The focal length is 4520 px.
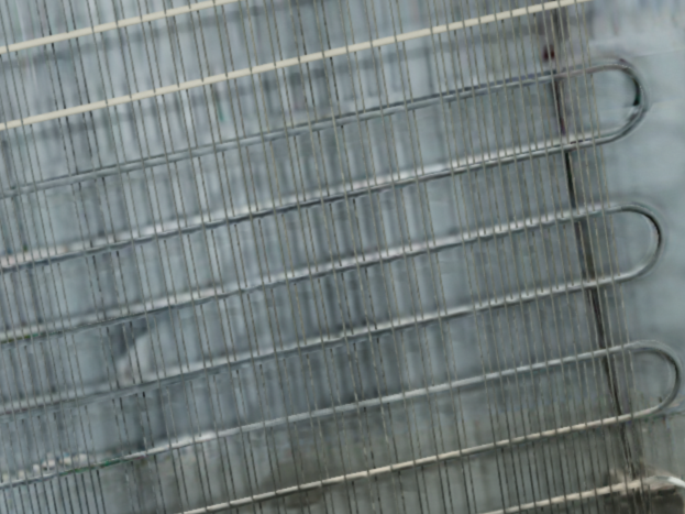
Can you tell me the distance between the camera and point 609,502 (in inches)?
120.63

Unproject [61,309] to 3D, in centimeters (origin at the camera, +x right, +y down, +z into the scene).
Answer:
(-18.2, 3.4, 291.8)

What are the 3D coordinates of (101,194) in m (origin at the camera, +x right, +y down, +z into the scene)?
(-0.154, -0.040, 2.886)

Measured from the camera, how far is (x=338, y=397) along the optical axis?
2.99 metres

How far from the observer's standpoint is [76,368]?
294.0 centimetres

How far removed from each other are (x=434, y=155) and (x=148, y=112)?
0.19 metres

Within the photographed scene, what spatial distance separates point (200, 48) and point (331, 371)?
255 mm

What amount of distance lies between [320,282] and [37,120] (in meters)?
0.23

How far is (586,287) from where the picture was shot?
295.5 centimetres

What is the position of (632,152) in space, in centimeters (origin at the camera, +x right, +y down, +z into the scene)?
(18.9, -6.8, 294.6)

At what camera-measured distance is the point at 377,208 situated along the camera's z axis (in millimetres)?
2928

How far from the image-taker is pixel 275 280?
293.8 centimetres

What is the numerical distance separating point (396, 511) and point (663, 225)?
266 mm

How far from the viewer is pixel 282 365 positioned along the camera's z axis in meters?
2.97

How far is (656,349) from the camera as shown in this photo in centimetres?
301.6

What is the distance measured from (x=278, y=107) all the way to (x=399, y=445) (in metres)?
0.27

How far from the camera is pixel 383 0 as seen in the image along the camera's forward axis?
9.387 feet

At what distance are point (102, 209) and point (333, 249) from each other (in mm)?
156
